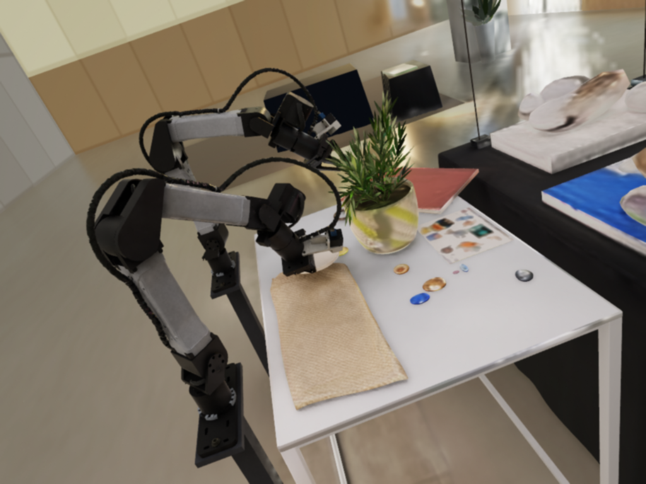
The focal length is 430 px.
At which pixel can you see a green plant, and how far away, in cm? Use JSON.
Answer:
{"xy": [385, 224], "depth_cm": 101.2}

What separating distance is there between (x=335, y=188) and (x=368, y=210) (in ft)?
0.642

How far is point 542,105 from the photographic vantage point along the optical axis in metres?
1.350

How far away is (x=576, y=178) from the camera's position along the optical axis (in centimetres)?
112.1

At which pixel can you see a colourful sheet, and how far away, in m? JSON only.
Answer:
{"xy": [461, 241], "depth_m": 1.040}

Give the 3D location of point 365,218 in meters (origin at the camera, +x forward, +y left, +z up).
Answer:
(1.018, -0.101, 0.055)

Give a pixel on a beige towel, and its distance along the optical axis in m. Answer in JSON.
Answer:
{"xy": [354, 353], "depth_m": 0.819}

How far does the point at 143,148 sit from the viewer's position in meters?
1.073

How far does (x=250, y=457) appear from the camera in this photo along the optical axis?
0.858 meters

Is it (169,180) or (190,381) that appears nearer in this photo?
(169,180)

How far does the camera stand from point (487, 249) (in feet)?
3.224

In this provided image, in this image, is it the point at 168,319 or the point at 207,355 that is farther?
the point at 207,355

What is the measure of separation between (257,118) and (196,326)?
530mm

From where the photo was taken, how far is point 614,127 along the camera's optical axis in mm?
1269

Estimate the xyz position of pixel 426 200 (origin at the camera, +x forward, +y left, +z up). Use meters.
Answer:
(1.251, -0.302, 0.120)

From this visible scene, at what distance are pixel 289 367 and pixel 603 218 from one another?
0.752m

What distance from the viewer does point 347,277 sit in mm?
1022

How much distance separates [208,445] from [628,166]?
116.2 centimetres

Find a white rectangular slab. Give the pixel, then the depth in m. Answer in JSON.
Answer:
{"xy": [592, 125], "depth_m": 1.325}

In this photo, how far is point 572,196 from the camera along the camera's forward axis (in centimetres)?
105.8
